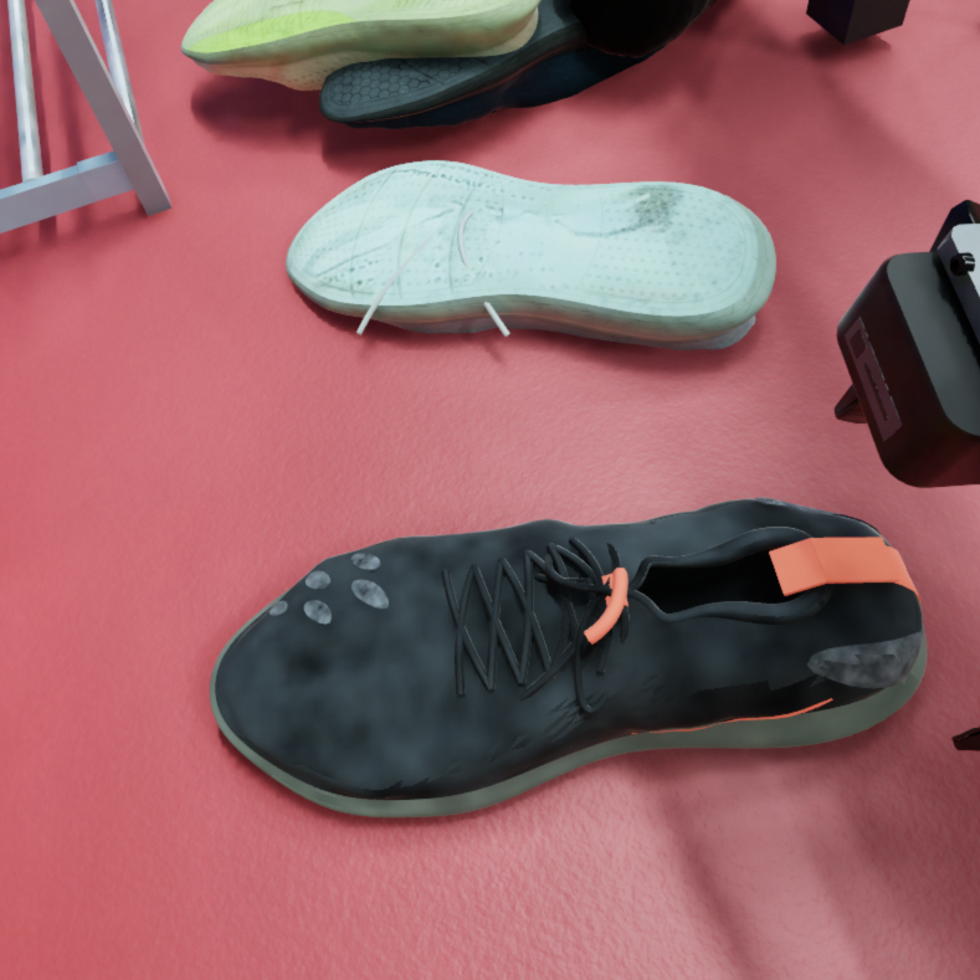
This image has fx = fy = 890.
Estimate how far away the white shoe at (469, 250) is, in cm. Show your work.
Actual span ≈ 26.7 cm
Edge pixels: (291, 242), (776, 265)
Span in pixels = sqrt((776 - 291)^2 + (265 - 242)^2) = 486 px
Depth = focal length * actual span / span in pixels = 890 * 26.7 / 486 = 48.9 cm
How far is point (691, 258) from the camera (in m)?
0.436
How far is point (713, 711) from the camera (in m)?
0.314
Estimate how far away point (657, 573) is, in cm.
34.7
